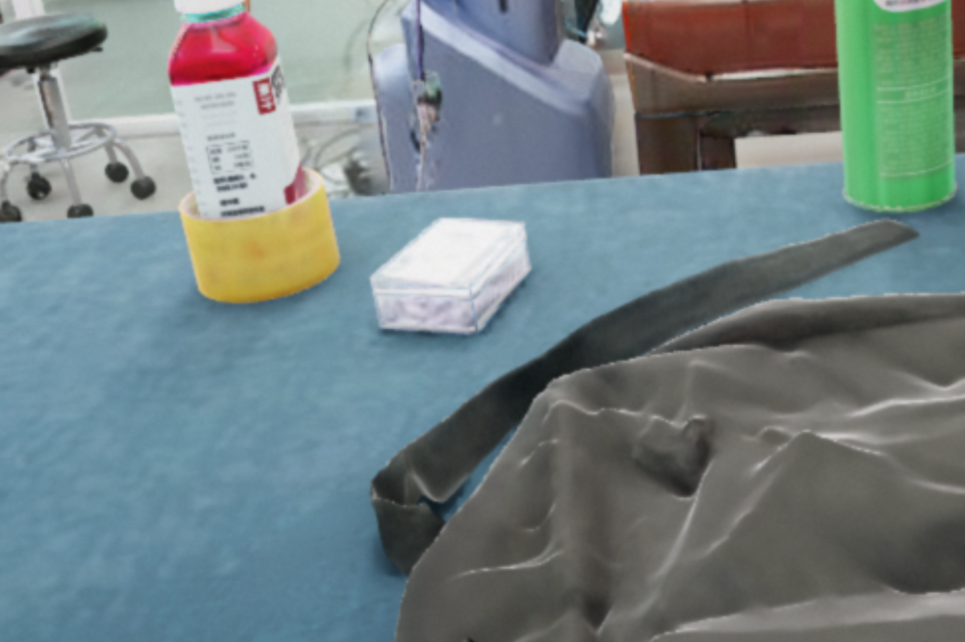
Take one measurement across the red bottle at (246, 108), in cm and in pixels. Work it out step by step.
Real size ≈ 6.6 cm
Edges: (178, 122), (287, 100)
Size in pixels = √((287 − 178)² + (122 − 100)²) = 111 px
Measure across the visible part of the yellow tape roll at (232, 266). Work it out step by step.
Real size ≈ 8.6 cm
Edges: (190, 254), (332, 223)
Size in pixels = √((332 − 190)² + (254 − 223)²) = 145 px
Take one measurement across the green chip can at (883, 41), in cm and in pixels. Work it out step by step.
Real size ≈ 6.4 cm
Edges: (836, 43), (950, 40)
Size in pixels = √((950 − 836)² + (43 − 40)²) = 114 px
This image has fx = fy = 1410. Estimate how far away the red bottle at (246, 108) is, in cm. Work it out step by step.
Depth = focal length × real size ÷ size in pixels = 1410 × 6.6 ÷ 111 = 83.8 cm
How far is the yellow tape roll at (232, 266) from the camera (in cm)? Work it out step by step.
Depth = focal length × real size ÷ size in pixels = 1410 × 8.6 ÷ 145 = 83.6 cm
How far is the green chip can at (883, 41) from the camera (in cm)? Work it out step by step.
Depth = focal length × real size ÷ size in pixels = 1410 × 6.4 ÷ 114 = 79.2 cm
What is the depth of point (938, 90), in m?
0.817
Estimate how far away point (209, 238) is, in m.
0.828
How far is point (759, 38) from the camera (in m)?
1.402
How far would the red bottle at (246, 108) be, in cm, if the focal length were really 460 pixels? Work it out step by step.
Depth = focal length × real size ÷ size in pixels = 460 × 6.6 ÷ 111 = 27.4 cm
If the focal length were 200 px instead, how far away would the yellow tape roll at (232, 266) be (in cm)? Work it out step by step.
Depth = focal length × real size ÷ size in pixels = 200 × 8.6 ÷ 145 = 11.9 cm
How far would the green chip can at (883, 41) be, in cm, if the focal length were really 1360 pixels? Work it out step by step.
Depth = focal length × real size ÷ size in pixels = 1360 × 6.4 ÷ 114 = 76.4 cm
